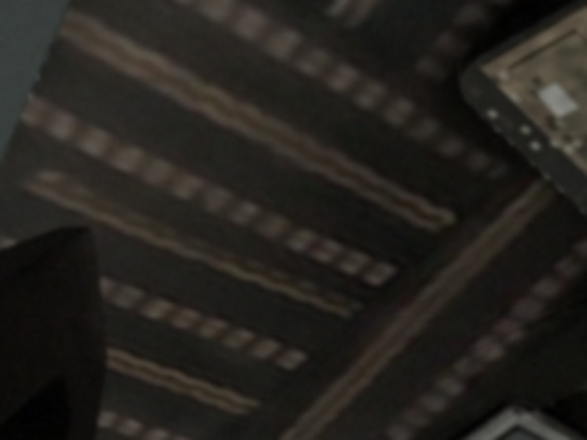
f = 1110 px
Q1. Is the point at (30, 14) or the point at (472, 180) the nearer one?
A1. the point at (30, 14)

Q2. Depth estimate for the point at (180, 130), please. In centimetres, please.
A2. 21.4 cm

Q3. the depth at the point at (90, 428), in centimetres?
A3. 9.8 cm

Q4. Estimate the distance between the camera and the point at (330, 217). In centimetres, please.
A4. 23.3 cm

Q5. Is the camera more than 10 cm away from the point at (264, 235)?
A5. yes

